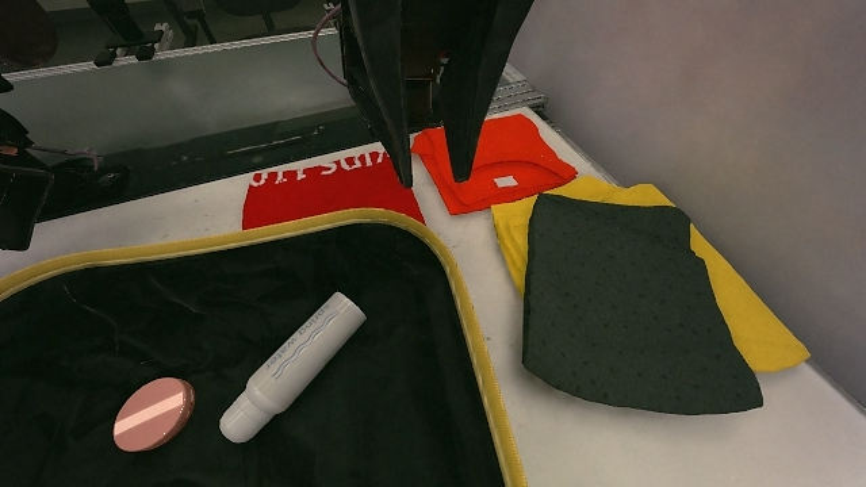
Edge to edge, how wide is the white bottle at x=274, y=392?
4.2 cm
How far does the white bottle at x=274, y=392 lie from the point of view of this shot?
23.3 cm
